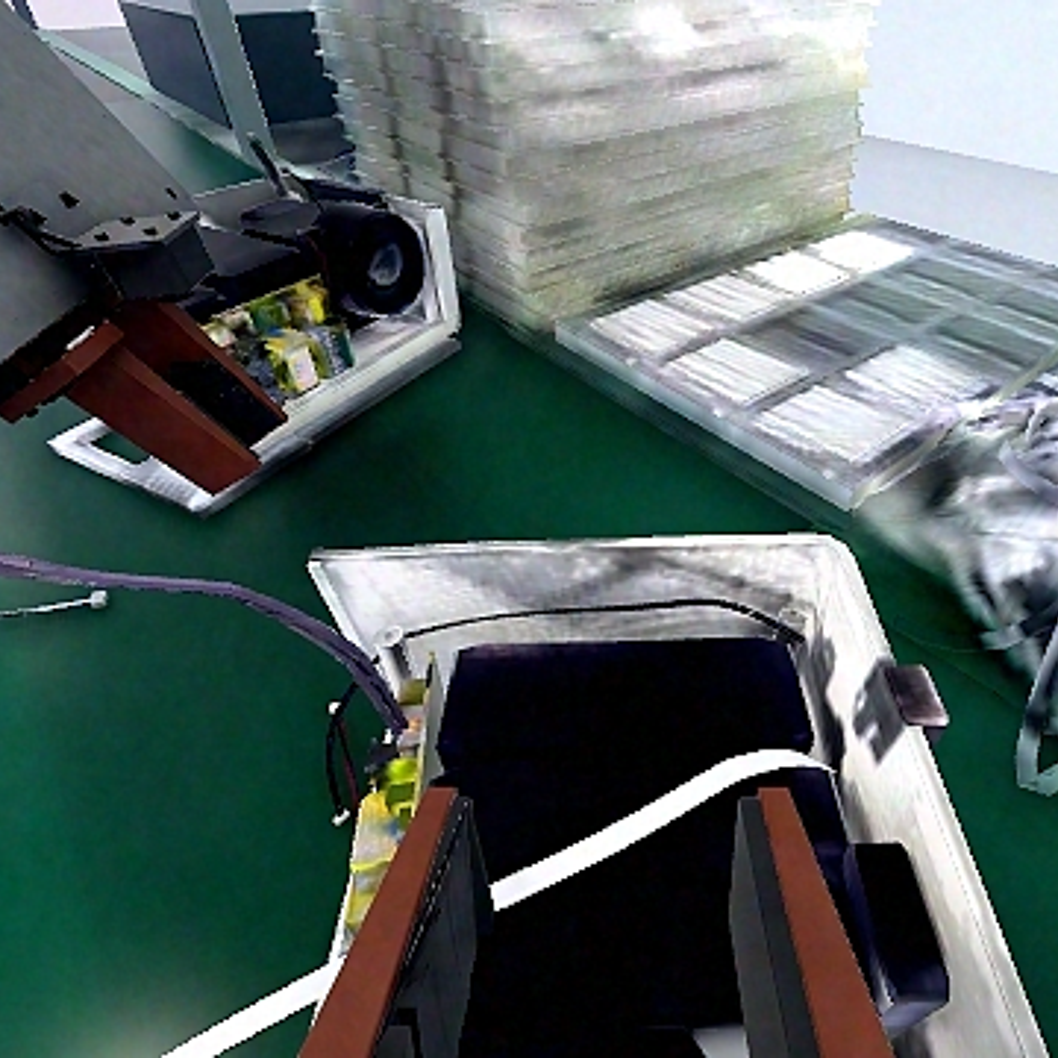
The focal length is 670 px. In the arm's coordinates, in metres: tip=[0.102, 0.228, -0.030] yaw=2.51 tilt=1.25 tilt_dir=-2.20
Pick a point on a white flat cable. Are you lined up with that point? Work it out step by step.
White flat cable: pixel (703, 786)
Spot straight below the gripper: (614, 988)
Offset right in the picture ≈ 0.021 m
Offset up in the picture ≈ 0.037 m
Picture right, in the arm's axes = (cos(yaw), sin(yaw)) = (cos(2.51), sin(2.51)) = (-0.807, 0.590)
Picture up, in the arm's axes = (-sin(yaw), cos(yaw)) = (-0.590, -0.807)
Move = offset right · picture right + offset up · picture up = 0.021 · (-0.807, 0.590) + 0.037 · (-0.590, -0.807) = (-0.039, -0.017) m
Target = tip + move = (0.102, 0.228) + (-0.039, -0.017) = (0.063, 0.211) m
Length of the move = √((-0.039)² + (-0.017)²) = 0.043 m
Lined up (within 0.02 m)? 0.043 ≥ 0.02, so no
